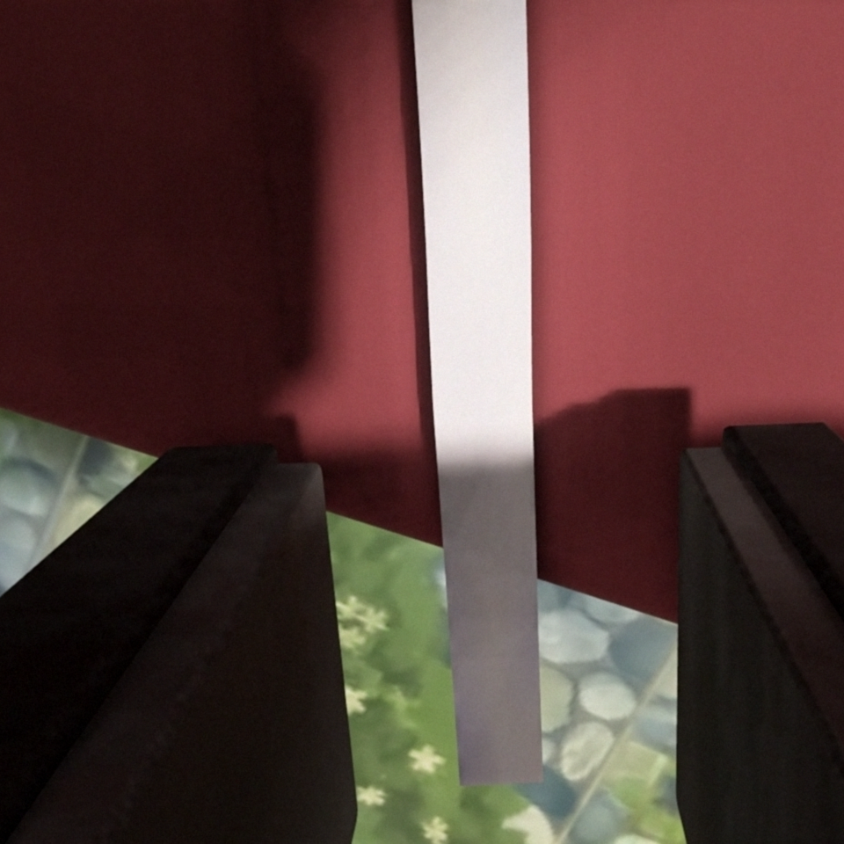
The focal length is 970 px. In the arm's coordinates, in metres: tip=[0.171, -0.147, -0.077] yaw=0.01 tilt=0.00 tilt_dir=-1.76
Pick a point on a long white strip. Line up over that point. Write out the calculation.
Long white strip: pixel (491, 311)
Going straight down, the gripper lands at: (510, 554)
Offset right in the picture ≈ -0.001 m
Offset up in the picture ≈ 0.020 m
Picture right, in the arm's axes = (cos(yaw), sin(yaw)) = (cos(0.01), sin(0.01)) = (1.000, 0.010)
Picture up, in the arm's axes = (-sin(yaw), cos(yaw)) = (-0.010, 1.000)
Move = offset right * picture right + offset up * picture up = -0.001 * (1.000, 0.010) + 0.020 * (-0.010, 1.000) = (-0.001, 0.020) m
Target = tip + move = (0.171, -0.147) + (-0.001, 0.020) = (0.170, -0.127) m
Distance to move = sqrt((-0.001)^2 + 0.020^2) = 0.02002 m
Lined up before the move (within 0.02 m)? 0.02002 >= 0.02, so no
